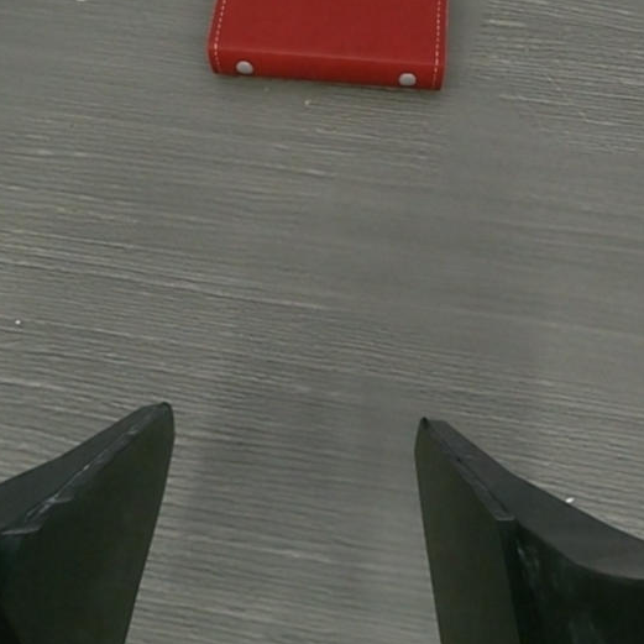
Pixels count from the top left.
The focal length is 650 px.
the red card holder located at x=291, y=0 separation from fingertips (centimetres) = 21.7
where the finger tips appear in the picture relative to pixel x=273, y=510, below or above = above
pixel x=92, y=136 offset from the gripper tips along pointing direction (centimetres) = 17.2
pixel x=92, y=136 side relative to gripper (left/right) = left
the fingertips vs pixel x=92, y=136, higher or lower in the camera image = lower
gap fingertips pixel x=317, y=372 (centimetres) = 10.8
